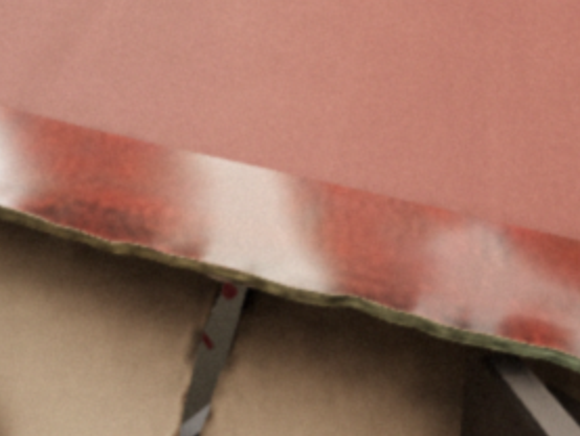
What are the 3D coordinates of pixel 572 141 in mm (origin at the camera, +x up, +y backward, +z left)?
(14, -124, -51)

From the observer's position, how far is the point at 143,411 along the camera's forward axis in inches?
4.72

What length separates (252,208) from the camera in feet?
0.357

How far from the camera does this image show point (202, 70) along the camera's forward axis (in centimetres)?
12.9

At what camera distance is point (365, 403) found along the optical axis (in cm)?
12.5

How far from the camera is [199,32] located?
13.6cm

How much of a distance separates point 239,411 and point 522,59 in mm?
90

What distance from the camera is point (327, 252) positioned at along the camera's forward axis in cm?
10.5

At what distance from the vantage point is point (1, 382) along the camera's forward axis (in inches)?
4.75

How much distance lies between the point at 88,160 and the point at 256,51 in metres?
0.043

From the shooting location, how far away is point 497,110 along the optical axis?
0.416ft

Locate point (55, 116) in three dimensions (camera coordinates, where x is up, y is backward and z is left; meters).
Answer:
(0.019, -0.118, 0.044)

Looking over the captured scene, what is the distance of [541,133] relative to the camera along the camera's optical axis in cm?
12.4

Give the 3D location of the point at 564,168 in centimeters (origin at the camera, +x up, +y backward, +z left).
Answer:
(0.9, -11.9, -4.8)
